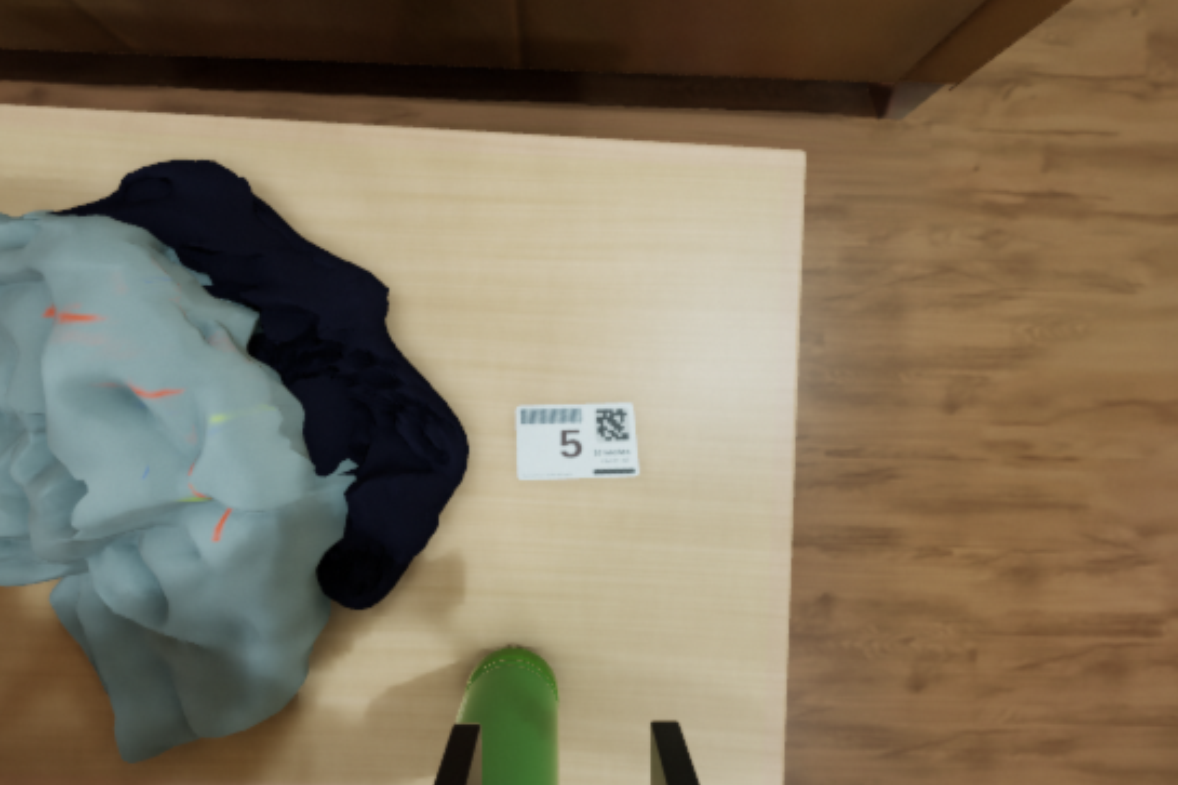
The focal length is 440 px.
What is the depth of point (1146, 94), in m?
0.794
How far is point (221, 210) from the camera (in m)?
0.277
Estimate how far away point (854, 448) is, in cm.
77.5
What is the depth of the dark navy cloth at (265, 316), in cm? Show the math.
Actual size ≈ 30.8 cm
Edge pixels: (155, 164), (428, 540)
Apparent size = √((428 − 155)² + (540 − 164)²) = 465 px
Depth = focal length × actual size / apparent size = 440 × 30.8 / 465 = 29.1 cm
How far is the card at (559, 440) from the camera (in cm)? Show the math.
Actual size ≈ 8.6 cm
Edge pixels: (516, 442), (635, 439)
Apparent size = √((635 − 516)² + (442 − 439)²) = 119 px
Depth = focal length × actual size / apparent size = 440 × 8.6 / 119 = 31.8 cm
